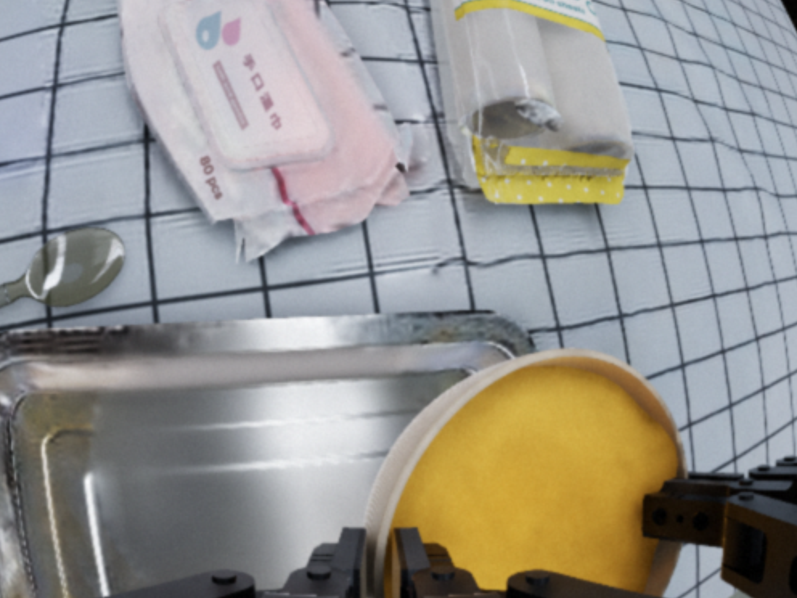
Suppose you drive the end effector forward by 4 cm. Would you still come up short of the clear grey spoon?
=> Yes.
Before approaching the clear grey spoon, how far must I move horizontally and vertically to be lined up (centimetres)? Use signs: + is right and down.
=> (-12.3, -10.0)
